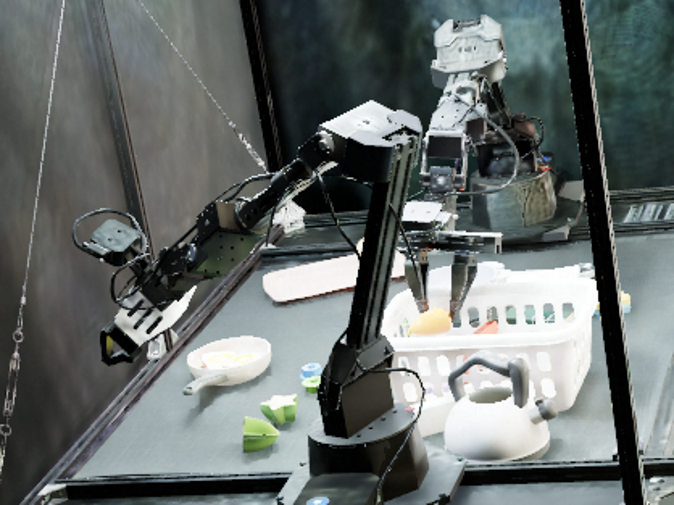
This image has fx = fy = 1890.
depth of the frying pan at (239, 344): 267 cm
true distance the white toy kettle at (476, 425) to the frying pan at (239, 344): 58 cm
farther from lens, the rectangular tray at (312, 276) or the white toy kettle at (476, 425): the rectangular tray
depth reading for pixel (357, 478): 206 cm
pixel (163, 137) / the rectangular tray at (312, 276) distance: 35 cm
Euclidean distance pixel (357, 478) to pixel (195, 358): 63 cm
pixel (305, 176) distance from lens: 202 cm
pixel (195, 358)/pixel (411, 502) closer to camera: pixel (411, 502)
